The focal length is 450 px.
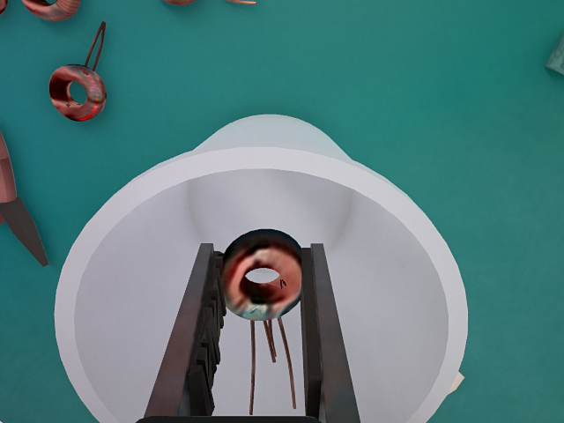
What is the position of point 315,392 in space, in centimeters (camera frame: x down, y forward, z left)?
(4.1, 10.3, -0.8)

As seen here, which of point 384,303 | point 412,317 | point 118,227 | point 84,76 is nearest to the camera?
point 118,227

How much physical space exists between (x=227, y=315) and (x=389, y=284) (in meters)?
0.090

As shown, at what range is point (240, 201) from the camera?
0.870 feet

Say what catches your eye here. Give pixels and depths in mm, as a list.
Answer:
- coil (266, 251): 130 mm

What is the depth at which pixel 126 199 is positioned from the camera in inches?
4.95

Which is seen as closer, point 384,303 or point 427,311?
point 427,311

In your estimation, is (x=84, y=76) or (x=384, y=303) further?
(x=84, y=76)

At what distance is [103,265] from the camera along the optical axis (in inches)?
6.06

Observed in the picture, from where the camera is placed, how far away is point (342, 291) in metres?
0.239

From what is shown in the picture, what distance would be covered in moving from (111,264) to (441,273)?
0.367 ft

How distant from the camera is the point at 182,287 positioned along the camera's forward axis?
23.1 cm

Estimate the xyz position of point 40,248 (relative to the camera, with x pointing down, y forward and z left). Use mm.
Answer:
(22, 269, 143)

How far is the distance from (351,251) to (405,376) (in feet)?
0.306

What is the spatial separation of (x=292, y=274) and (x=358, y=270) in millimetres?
108

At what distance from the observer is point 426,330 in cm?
16.1

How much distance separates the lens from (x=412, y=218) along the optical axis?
128 mm

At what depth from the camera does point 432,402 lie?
0.505ft
